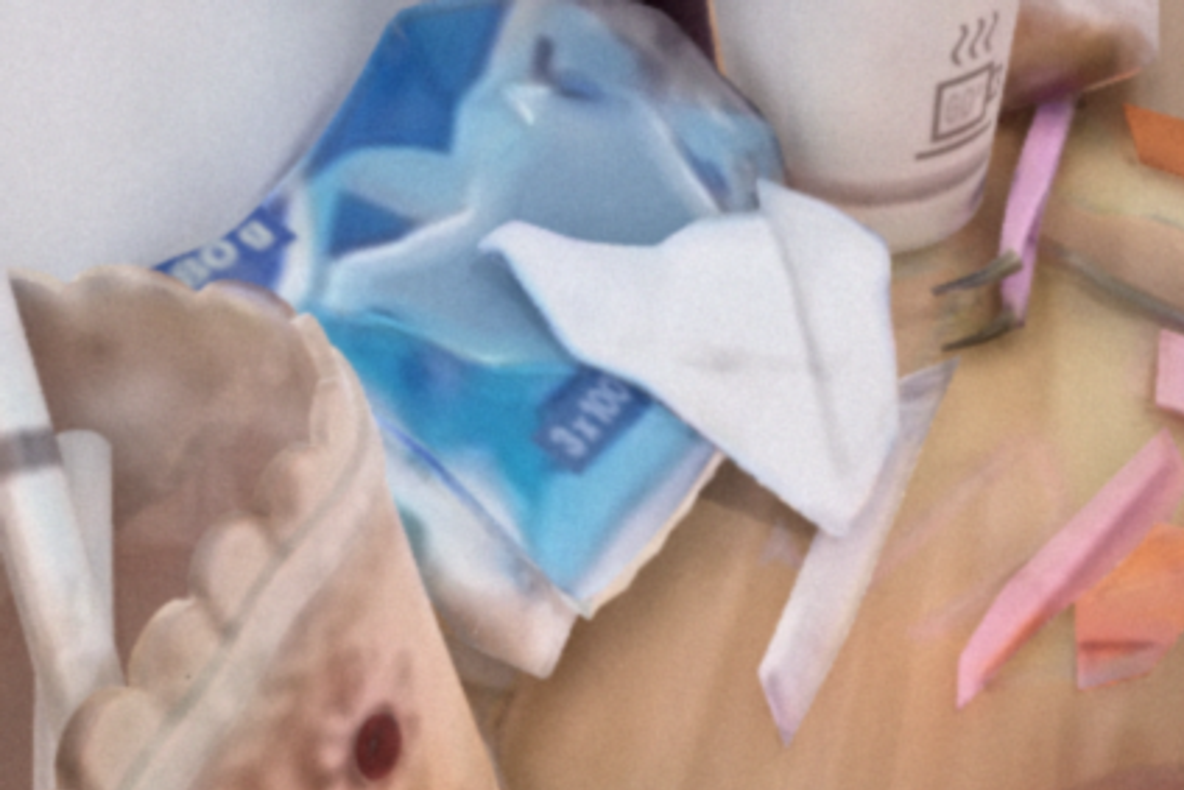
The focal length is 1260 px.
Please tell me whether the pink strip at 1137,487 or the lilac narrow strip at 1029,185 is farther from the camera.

lilac narrow strip

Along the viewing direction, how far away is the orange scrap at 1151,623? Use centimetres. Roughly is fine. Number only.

22

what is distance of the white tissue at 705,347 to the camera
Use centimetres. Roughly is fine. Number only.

25

